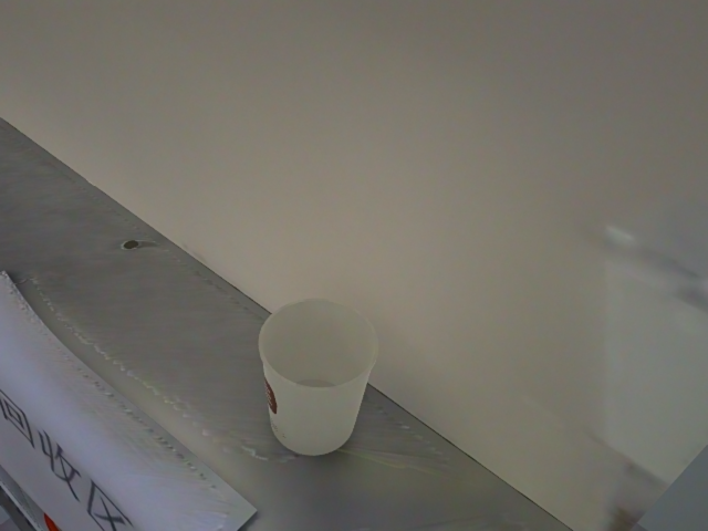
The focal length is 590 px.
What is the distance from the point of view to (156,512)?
1.147ft

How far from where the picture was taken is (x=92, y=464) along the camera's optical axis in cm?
37.3

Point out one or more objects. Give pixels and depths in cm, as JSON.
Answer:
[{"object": "white paper cup", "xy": [323, 392], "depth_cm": 33.1}]

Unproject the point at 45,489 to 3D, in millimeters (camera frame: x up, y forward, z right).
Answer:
(-177, 471, -244)

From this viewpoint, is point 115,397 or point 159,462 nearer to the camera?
point 159,462

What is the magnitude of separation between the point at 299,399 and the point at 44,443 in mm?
213

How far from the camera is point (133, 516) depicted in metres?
0.36

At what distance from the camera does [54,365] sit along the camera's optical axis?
0.41 m

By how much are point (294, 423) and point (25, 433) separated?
0.23m

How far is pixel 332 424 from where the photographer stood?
0.36 meters

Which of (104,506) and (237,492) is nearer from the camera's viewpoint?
(237,492)

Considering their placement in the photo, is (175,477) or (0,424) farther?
(0,424)

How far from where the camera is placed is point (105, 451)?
373 mm

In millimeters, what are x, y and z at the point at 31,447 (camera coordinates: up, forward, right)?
(-140, 457, -248)

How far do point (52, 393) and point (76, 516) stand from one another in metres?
0.11

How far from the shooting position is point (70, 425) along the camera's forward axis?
0.39 metres

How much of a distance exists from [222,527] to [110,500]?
3.59 inches

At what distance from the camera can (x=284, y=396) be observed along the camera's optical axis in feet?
1.14
